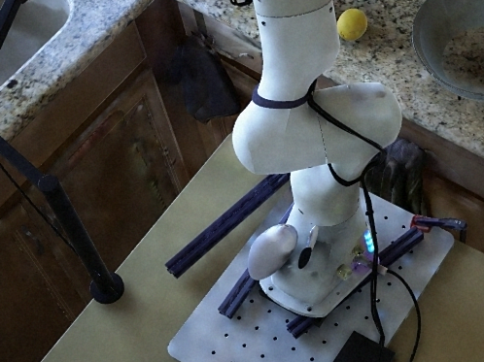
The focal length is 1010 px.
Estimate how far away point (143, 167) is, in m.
2.464
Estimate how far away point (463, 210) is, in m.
2.138
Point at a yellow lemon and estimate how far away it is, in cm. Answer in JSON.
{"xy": [348, 20], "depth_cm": 196.9}
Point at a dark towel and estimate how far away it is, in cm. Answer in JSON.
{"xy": [207, 84], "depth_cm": 230.9}
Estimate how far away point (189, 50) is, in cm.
223.9
